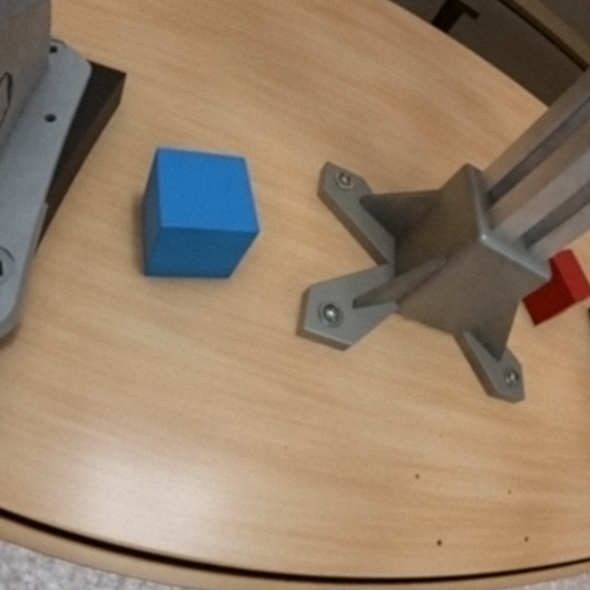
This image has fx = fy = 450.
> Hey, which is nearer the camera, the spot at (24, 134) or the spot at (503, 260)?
spot at (24, 134)
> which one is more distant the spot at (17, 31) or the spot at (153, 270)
spot at (153, 270)
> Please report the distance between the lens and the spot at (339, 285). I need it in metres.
0.22
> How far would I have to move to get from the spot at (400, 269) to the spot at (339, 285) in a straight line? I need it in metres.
0.04
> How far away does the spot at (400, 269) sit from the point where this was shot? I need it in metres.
0.24
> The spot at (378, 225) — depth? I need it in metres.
0.26
